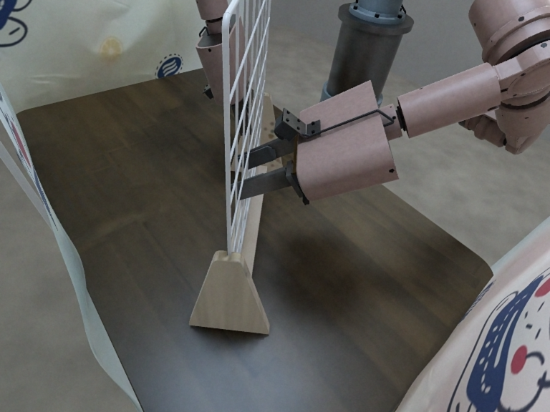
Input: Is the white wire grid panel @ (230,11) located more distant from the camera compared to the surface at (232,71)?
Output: no
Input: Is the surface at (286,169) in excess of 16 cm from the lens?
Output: yes
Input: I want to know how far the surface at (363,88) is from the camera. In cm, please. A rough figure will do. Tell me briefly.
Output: Looks like 37 cm.
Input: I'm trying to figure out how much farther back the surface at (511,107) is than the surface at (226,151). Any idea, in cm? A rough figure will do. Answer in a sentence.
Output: It's 15 cm farther away.
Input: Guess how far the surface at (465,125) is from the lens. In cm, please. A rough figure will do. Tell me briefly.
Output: Approximately 56 cm.
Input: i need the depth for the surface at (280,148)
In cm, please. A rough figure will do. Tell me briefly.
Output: Roughly 42 cm from the viewpoint.
